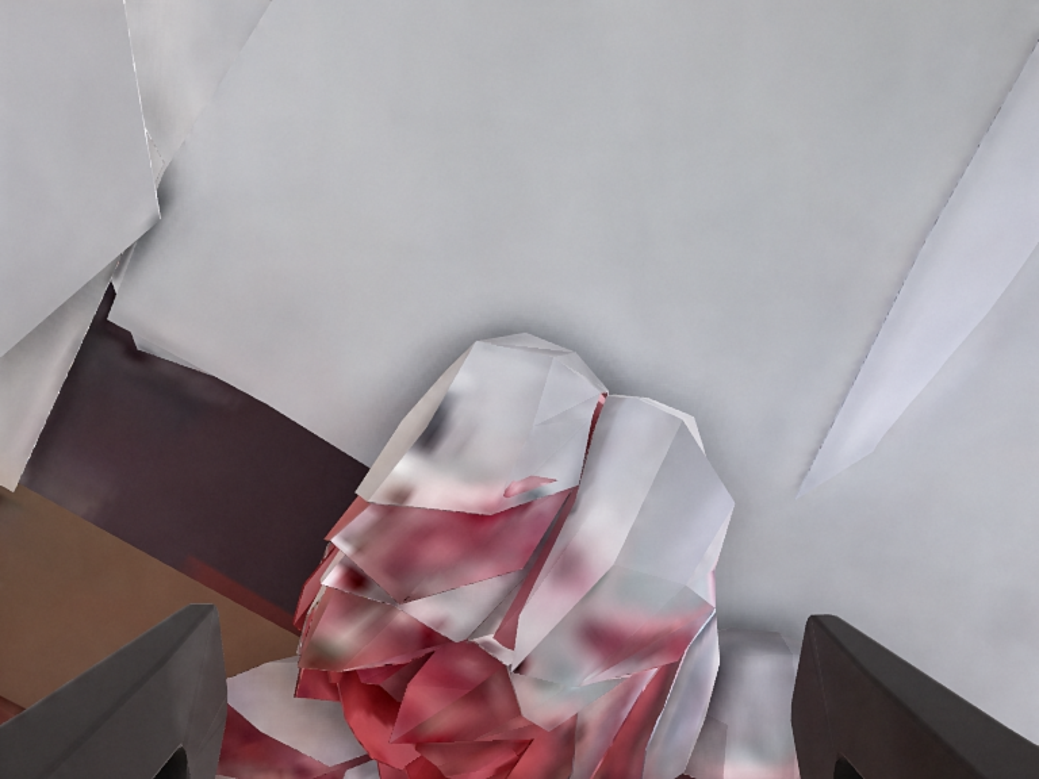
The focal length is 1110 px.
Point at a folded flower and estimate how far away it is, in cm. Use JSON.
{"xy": [560, 553], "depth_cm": 10.8}
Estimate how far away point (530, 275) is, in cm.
13.0
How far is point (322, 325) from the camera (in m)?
0.13
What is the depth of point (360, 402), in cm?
13.9
